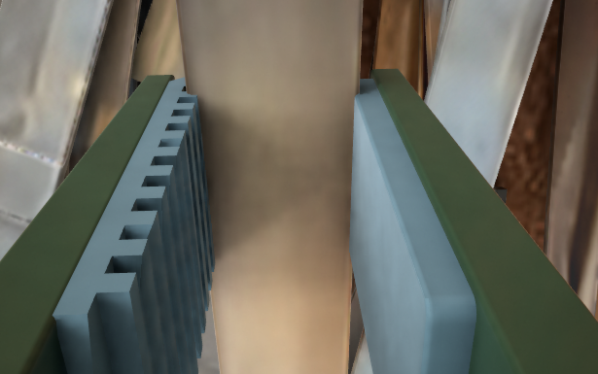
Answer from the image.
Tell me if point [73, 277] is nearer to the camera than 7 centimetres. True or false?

true

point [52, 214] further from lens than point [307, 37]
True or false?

false

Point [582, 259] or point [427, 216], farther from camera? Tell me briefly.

Point [582, 259], by depth.

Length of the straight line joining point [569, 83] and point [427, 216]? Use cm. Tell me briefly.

Roughly 20.5 centimetres.

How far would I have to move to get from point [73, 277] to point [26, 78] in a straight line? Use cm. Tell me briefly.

~16.7 centimetres

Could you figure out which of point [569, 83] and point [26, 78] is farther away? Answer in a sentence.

Point [569, 83] sits farther back.

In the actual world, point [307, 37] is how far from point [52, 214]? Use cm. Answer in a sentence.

It's about 3.4 centimetres.

